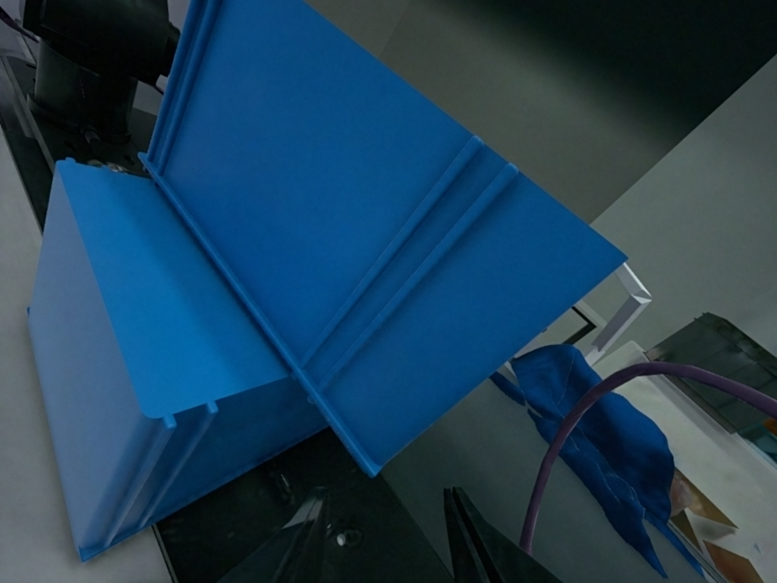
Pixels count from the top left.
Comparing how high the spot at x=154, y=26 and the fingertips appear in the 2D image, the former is higher.
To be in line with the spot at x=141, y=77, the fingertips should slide 22.5 cm left.
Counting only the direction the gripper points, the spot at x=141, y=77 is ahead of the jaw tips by 10.2 cm.
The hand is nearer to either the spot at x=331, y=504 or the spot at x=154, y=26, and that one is the spot at x=331, y=504.
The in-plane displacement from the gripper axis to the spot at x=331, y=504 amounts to 3.7 cm left and 3.2 cm down.
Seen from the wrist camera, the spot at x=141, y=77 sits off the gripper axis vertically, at 31.4 cm up.
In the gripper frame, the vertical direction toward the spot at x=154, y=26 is up.
